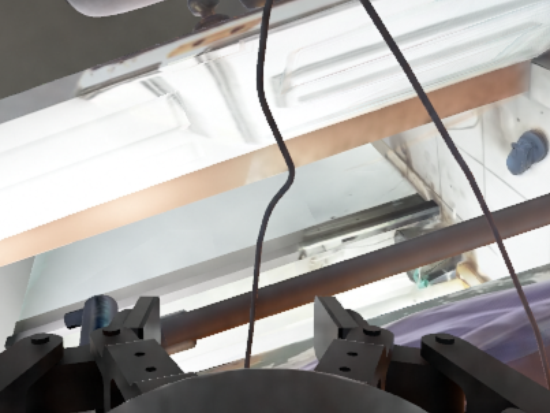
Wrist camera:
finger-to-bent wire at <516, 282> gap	0.132 m
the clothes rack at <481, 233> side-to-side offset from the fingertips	0.144 m to the right
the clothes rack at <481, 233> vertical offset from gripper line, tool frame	0.016 m up
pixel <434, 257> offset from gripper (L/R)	0.117 m to the right
